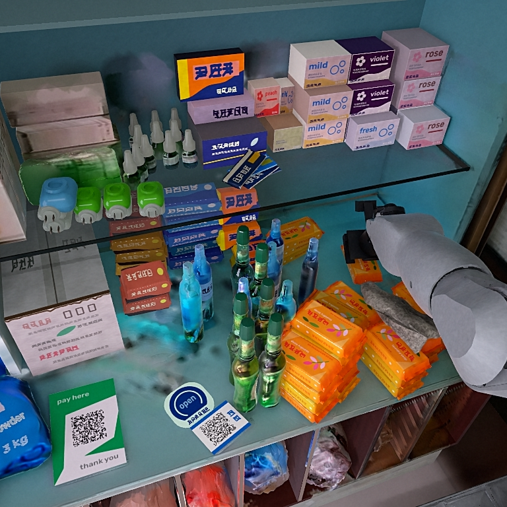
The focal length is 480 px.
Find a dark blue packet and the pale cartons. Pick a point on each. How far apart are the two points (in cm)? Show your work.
Dark blue packet: at (236, 175), depth ≈ 94.9 cm
Pale cartons: at (82, 124), depth ≈ 84.2 cm
Gap across the image ≈ 27.6 cm
Depth gap = 94.9 - 84.2 = 10.7 cm
Distance = sqrt(gap across the image^2 + depth gap^2) = sqrt(27.6^2 + 10.7^2) = 29.6 cm
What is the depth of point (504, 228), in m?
1.187
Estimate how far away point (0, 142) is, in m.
0.774
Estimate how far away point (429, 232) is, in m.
0.760
